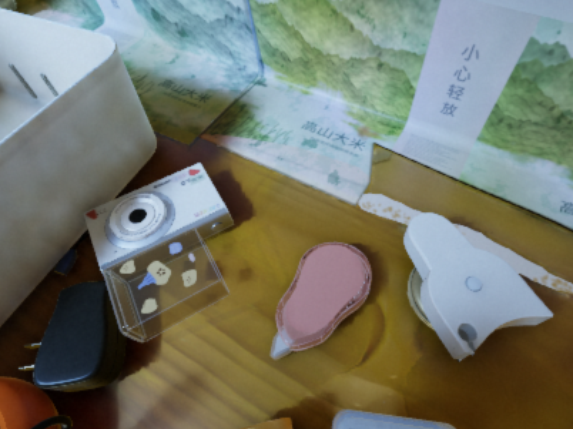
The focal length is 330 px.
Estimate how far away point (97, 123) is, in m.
0.228
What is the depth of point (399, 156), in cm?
28.9
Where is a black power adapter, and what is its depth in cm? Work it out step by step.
Location: (77, 319)
Edges: (71, 285), (71, 391)
Size in the image = 391 − 285 = 106 px
Physical size ≈ 6.1 cm
Depth = focal length × physical size / size in the image = 330 × 6.1 / 106 = 19.0 cm
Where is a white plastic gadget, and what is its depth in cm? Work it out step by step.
Location: (459, 305)
Edges: (439, 215), (496, 329)
Size in the image = √((496 − 439)² + (329 − 215)²) = 127 px
Physical size ≈ 7.4 cm
Depth = focal length × physical size / size in the image = 330 × 7.4 / 127 = 19.2 cm
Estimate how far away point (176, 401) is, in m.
0.196
